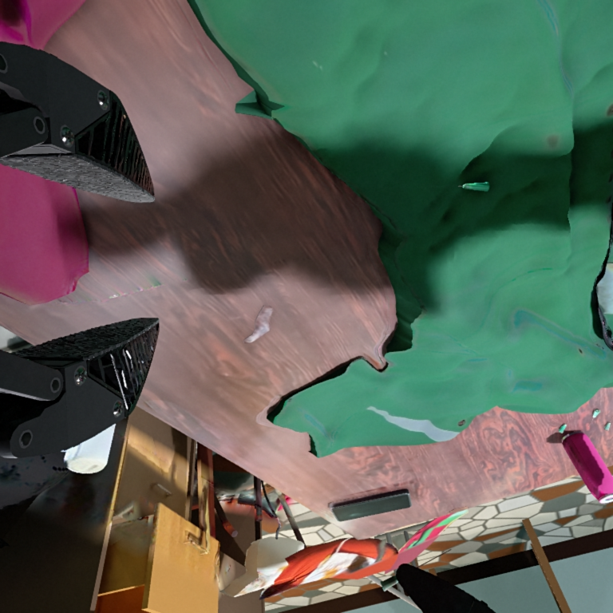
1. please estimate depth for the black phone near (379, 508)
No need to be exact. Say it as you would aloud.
Thirty-three inches.
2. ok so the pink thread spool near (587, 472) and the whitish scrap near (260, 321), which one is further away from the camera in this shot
The pink thread spool.
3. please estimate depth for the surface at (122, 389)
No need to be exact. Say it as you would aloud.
Six inches.
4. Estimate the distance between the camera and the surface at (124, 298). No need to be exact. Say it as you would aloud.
Seventeen inches.
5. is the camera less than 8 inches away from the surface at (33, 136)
Yes.
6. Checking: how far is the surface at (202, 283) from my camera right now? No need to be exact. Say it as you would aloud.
Seventeen inches.
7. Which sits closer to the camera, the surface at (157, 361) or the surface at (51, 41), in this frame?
The surface at (51, 41).
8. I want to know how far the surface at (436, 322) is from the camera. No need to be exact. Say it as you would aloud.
Seventeen inches.
